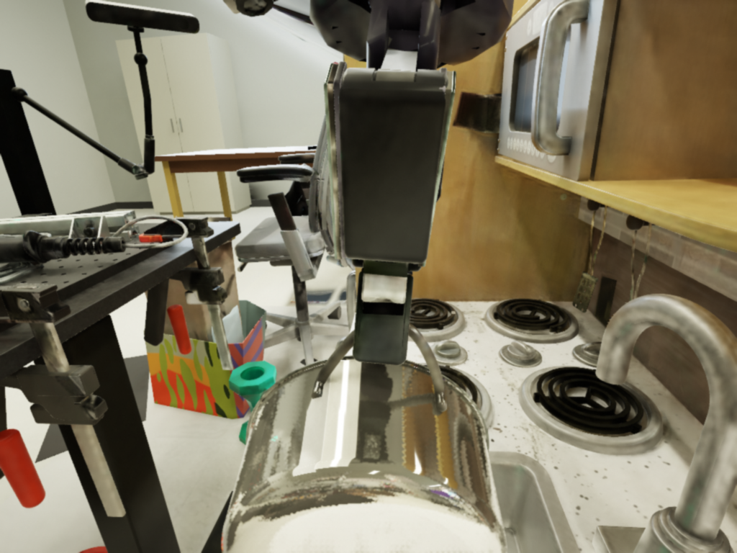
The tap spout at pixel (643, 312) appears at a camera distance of 0.240 m.
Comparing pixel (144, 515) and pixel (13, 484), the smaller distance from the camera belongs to pixel (13, 484).
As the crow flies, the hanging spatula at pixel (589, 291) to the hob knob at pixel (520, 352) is 0.120 m.
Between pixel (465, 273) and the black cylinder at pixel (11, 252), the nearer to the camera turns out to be the black cylinder at pixel (11, 252).
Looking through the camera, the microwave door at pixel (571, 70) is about 0.332 m away.
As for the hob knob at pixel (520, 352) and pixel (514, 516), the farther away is the hob knob at pixel (520, 352).
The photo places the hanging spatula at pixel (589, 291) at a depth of 0.518 m.
